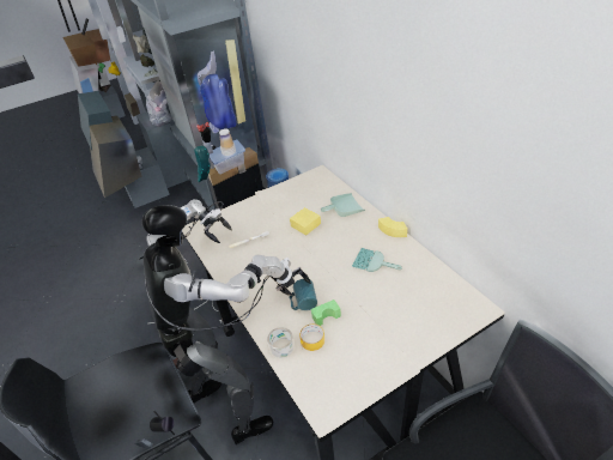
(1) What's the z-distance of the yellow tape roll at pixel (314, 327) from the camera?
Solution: Close to 1.71 metres.
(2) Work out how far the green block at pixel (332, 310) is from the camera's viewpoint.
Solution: The green block at pixel (332, 310) sits about 1.74 metres away.
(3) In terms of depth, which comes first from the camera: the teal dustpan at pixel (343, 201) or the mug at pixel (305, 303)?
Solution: The mug is nearer the lens.
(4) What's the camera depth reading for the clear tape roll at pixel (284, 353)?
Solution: The clear tape roll at pixel (284, 353) sits about 1.63 metres away.
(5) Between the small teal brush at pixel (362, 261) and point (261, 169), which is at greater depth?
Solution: point (261, 169)
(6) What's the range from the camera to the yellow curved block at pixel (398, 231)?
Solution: Estimated at 2.03 metres.
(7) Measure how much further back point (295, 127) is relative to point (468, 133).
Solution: Just about 1.12 metres.
